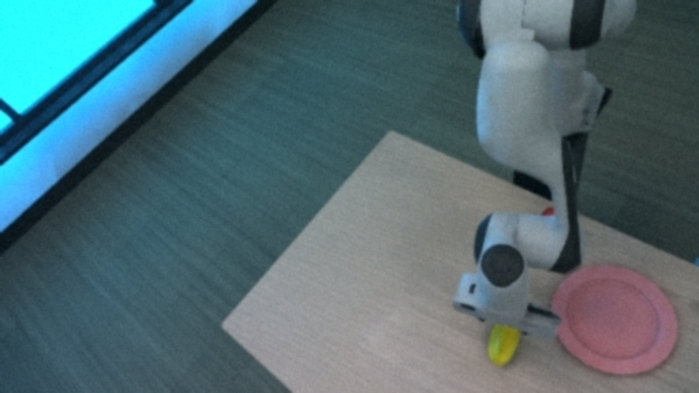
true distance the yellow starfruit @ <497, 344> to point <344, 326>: 0.38 metres
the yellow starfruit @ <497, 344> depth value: 1.09 metres
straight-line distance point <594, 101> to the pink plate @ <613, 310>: 0.52 metres
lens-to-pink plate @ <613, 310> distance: 1.11 metres
